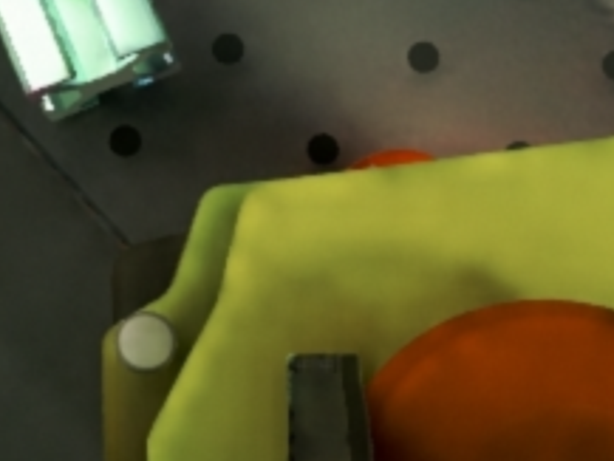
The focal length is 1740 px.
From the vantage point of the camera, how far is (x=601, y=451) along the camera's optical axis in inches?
6.13

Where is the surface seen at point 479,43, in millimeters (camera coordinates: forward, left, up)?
(320, -32, 34)

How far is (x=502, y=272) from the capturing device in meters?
0.191

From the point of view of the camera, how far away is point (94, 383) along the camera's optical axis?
1.044 feet

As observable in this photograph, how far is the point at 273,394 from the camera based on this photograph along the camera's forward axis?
187 mm

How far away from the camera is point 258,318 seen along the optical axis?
18.8 centimetres

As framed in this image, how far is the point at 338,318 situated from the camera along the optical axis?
0.189 metres

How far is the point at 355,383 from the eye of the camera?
16.0cm

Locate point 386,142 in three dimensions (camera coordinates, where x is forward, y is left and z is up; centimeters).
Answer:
(31.6, -1.4, 1.6)

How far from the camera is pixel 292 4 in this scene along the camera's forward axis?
31.9cm

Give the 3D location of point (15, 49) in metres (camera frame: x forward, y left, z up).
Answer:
(0.288, 0.048, 0.030)

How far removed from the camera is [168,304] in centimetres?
20.0

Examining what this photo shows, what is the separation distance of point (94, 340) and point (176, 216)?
29mm
